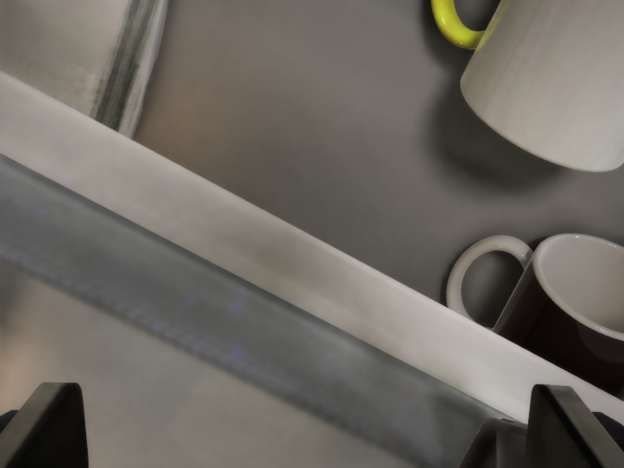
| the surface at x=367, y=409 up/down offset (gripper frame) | down by 0.047m |
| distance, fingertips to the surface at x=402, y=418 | 0.100m |
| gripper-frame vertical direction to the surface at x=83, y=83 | up |
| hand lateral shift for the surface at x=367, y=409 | right by 0.020m |
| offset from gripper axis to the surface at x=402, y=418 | right by 0.032m, down by 0.052m |
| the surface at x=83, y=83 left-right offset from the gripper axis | left by 0.114m |
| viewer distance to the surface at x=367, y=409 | 0.227m |
